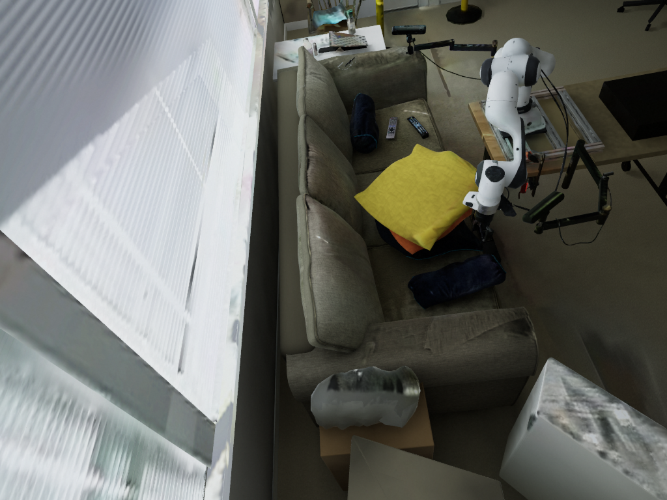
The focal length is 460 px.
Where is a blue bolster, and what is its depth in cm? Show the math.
Pixel: (363, 118)
Endpoints: (349, 123), (377, 123)
Size in pixels = 377 - 349 = 28 px
True size ≈ 17.6 cm
Distance from the camera = focal length · true size / size in pixels = 460 · 17.6 / 28 = 289.1 cm
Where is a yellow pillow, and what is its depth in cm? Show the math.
Pixel: (411, 211)
Endpoints: (387, 227), (457, 155)
Size in pixels = √((457 - 387)² + (227 - 155)²) = 100 px
True size ≈ 44.0 cm
Distance from the camera = focal length · true size / size in pixels = 460 · 44.0 / 100 = 202.4 cm
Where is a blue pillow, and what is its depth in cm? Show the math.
Pixel: (453, 288)
Endpoints: (413, 294), (501, 265)
Size in pixels = √((501 - 413)² + (294 - 265)²) = 93 px
True size ≈ 39.6 cm
Distance from the camera = focal length · true size / size in pixels = 460 · 39.6 / 93 = 195.9 cm
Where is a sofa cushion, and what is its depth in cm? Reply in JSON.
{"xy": [342, 325], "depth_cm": 164.4}
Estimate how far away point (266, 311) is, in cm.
241.9
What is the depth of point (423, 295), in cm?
202.4
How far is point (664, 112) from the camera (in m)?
2.078
